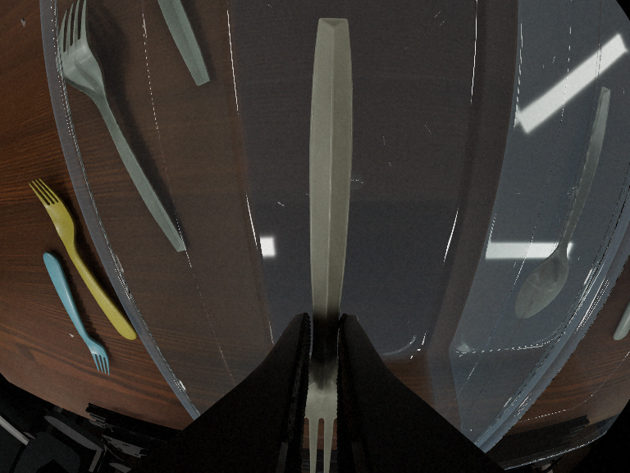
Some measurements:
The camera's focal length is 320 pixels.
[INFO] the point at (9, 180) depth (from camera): 17.1 centimetres
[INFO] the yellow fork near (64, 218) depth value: 18.2 centimetres
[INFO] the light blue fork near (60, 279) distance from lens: 21.0 centimetres
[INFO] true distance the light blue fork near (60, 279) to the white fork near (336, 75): 27.1 centimetres
